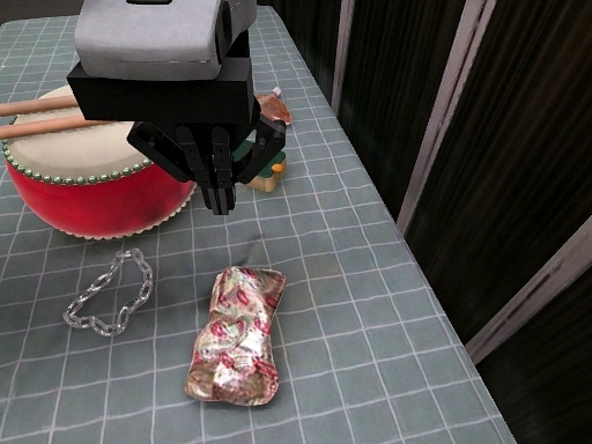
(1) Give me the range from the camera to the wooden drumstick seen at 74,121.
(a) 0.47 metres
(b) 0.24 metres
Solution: a
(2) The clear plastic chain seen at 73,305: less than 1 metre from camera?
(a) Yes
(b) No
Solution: a
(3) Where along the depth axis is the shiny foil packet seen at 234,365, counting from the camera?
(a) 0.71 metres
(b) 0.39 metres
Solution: b
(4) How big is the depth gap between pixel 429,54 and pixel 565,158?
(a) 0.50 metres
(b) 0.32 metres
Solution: b
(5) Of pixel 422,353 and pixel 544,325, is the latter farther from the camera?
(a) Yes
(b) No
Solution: a
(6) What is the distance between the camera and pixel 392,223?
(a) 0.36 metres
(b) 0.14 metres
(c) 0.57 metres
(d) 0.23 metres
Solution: c
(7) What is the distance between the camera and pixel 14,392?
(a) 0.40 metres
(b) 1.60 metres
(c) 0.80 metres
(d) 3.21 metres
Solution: a
